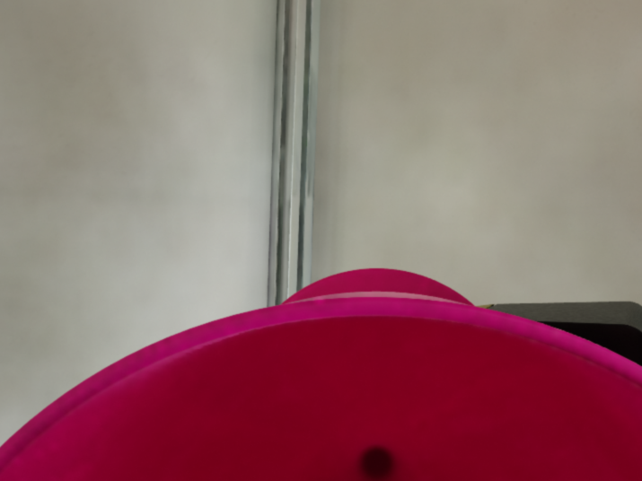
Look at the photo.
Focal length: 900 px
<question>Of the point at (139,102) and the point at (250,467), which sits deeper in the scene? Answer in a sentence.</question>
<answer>Between the point at (139,102) and the point at (250,467), the one lying at greater depth is the point at (139,102).</answer>
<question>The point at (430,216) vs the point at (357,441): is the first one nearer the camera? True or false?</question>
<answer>false</answer>
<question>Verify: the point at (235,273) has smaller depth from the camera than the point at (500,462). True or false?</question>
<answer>false</answer>
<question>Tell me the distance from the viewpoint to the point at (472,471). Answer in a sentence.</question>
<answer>The point at (472,471) lies at roughly 16.1 cm from the camera.</answer>
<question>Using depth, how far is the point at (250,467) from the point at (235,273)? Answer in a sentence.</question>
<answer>Measured in 3D, the distance from the point at (250,467) to the point at (235,273) is 70.7 cm.</answer>
